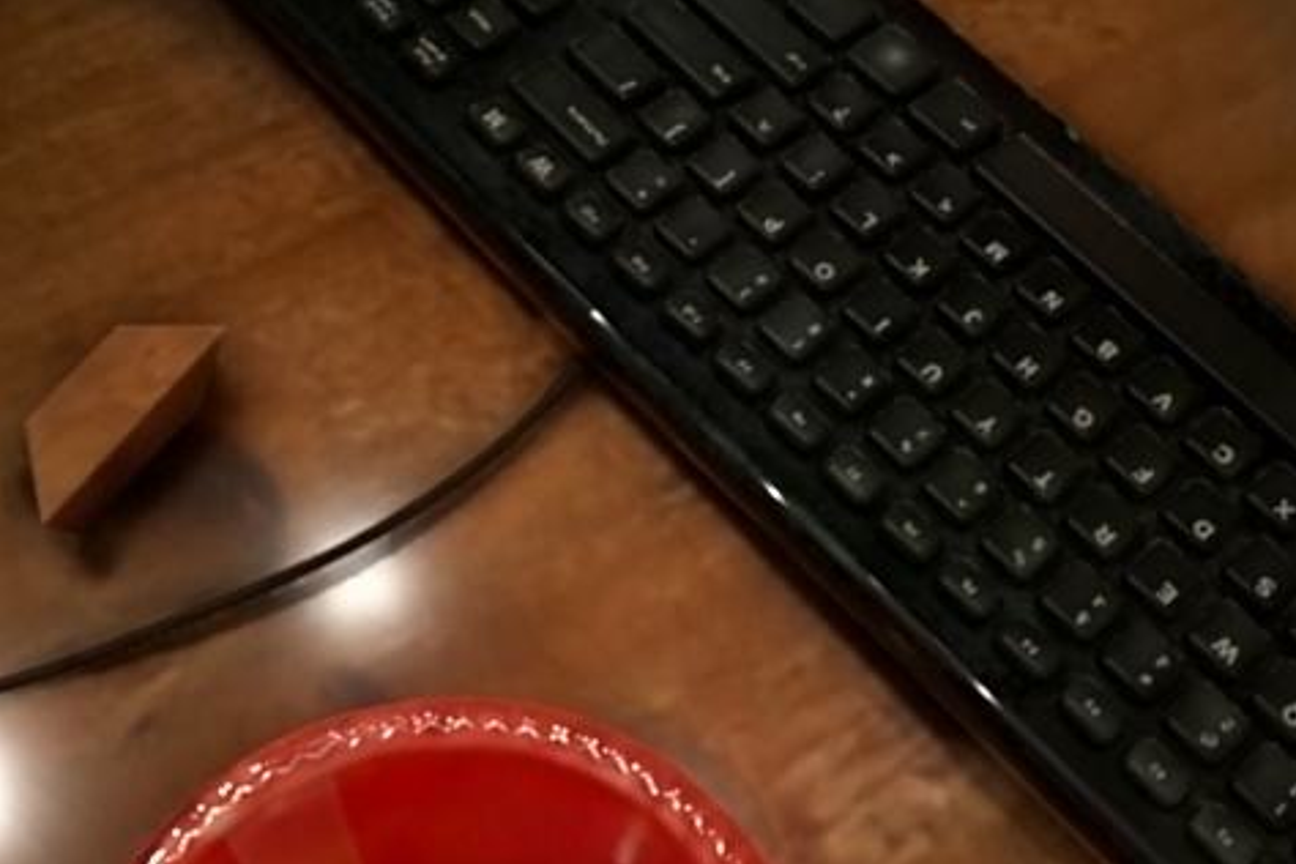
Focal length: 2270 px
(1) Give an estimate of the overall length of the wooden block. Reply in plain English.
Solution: I'd put the wooden block at 0.054 metres.
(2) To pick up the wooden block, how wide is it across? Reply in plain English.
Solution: Around 0.028 metres, I'd say.
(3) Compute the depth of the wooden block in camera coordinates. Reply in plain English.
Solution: Its depth is about 0.525 metres.
